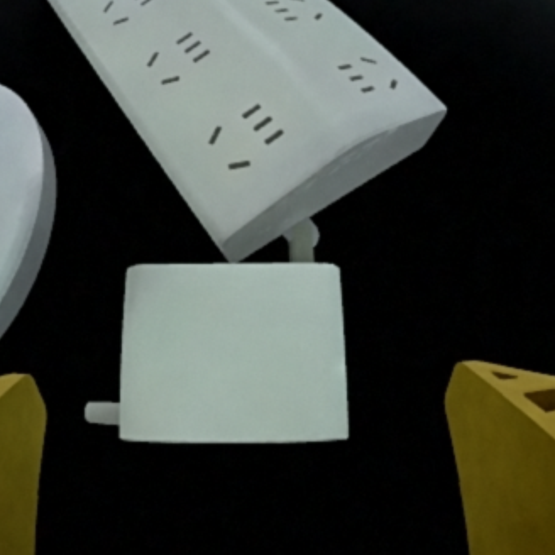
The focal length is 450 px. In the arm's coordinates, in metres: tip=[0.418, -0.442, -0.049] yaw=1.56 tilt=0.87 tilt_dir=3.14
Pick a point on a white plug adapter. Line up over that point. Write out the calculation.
White plug adapter: at (290, 373)
Spot straight below the gripper: (245, 394)
Error right in the image ≈ 0.013 m
Error up in the image ≈ 0.006 m
Image right, in the arm's axes = (cos(yaw), sin(yaw)) = (cos(1.56), sin(1.56)) = (0.011, 1.000)
Image up, in the arm's axes = (-sin(yaw), cos(yaw)) = (-1.000, 0.011)
Move = error right × image right + error up × image up = 0.013 × (0.011, 1.000) + 0.006 × (-1.000, 0.011) = (-0.006, 0.013) m
Target = tip + move = (0.418, -0.442) + (-0.006, 0.013) = (0.412, -0.429) m
Distance to move = √((-0.006)² + 0.013²) = 0.014 m
Lined up to begin with (within 0.02 m)? 0.014 < 0.02, so yes
